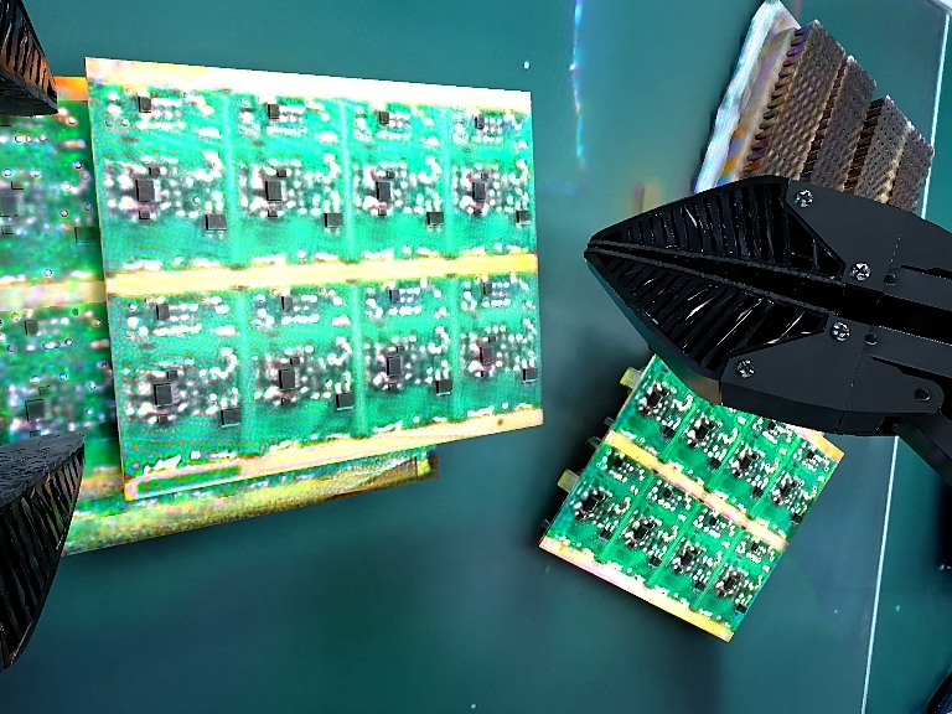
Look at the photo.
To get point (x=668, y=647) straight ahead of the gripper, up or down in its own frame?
down
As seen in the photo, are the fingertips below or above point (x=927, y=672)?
above
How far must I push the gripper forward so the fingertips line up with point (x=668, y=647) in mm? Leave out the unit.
199
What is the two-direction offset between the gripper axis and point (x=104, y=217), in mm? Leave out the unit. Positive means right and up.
[+4, +13]
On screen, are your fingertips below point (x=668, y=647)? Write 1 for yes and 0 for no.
0
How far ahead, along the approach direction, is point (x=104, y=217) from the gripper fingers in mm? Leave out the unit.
10
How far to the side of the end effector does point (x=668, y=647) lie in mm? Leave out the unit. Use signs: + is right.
+159
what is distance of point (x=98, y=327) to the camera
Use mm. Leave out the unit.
215
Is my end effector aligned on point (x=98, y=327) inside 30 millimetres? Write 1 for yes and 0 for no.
1
